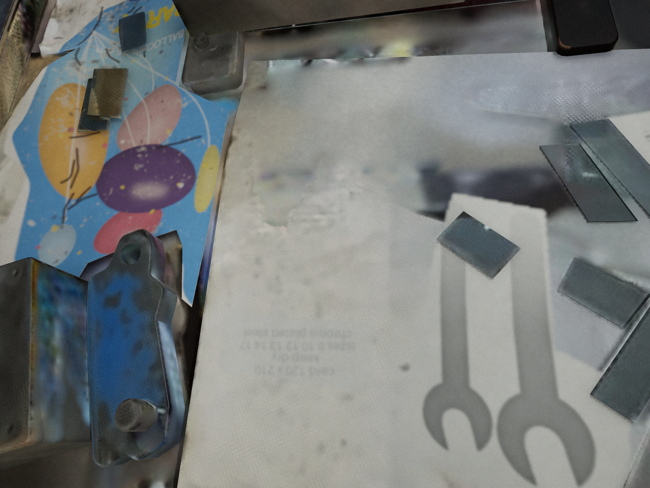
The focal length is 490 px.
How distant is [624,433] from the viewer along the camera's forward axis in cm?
22.7

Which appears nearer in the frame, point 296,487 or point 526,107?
point 296,487

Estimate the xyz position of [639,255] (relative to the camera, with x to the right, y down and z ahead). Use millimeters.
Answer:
(163, 6, 251)

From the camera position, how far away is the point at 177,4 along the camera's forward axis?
0.345 metres

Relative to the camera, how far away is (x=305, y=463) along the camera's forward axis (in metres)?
0.249

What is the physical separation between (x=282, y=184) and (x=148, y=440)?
16.7cm

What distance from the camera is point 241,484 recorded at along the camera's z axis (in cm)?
25.1

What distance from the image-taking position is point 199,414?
10.51 inches

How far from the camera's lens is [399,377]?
0.256 meters

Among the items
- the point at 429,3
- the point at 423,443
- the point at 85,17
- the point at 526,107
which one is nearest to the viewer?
the point at 423,443

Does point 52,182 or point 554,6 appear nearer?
point 554,6

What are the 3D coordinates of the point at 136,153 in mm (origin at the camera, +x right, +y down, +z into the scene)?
(-139, -66, 357)

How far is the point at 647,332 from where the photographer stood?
237 mm

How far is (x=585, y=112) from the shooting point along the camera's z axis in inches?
11.41

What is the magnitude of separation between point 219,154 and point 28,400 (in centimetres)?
18.8

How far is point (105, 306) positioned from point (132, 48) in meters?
0.217

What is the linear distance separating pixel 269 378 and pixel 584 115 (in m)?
0.239
